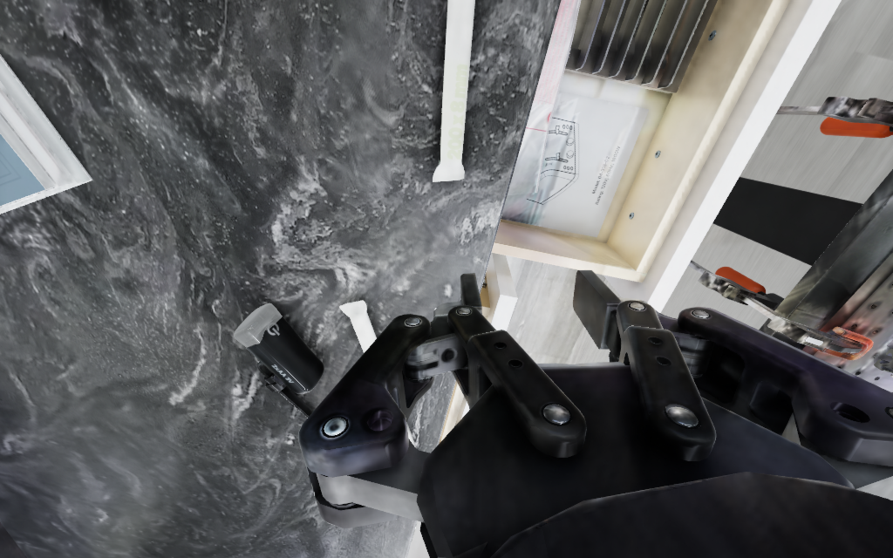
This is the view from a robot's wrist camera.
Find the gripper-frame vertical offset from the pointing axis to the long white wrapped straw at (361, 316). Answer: down: 7.0 cm
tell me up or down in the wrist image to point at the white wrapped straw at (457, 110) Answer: up
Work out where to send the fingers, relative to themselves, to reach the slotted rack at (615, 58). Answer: right: 11.5 cm, up: 13.8 cm, forward: 21.9 cm
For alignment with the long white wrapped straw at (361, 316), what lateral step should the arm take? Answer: left: 11.4 cm
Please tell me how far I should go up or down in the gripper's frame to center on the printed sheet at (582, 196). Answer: up: 0.6 cm
